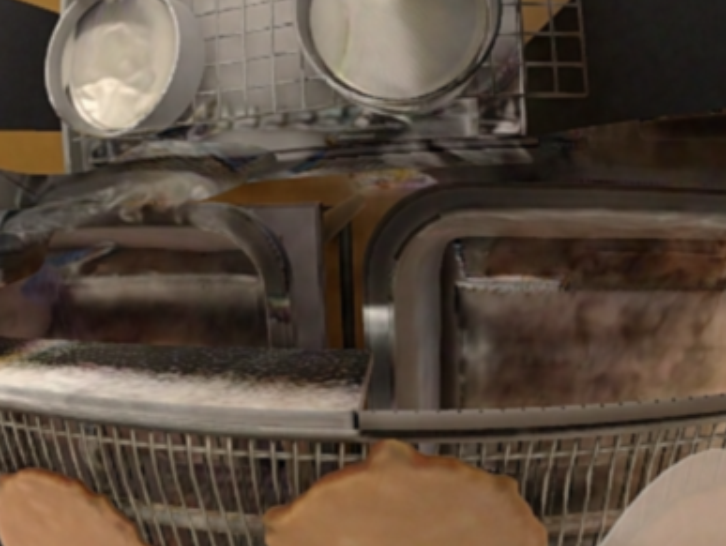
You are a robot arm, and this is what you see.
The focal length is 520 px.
Of the point at (295, 334) and the point at (14, 321), the lower depth value goes to the point at (295, 334).
Measured from the camera, the closer of the patty near (458, 533) and the point at (710, 284) is the patty near (458, 533).
The range from the camera to the point at (121, 259) is 0.522 m.
The point at (212, 167) appears at a camera distance of 0.352 m.
The direct distance between the patty near (458, 533) and the point at (14, 321) works out to 0.631 m.
The estimated depth of the point at (383, 357) from the camera is 0.314 m.
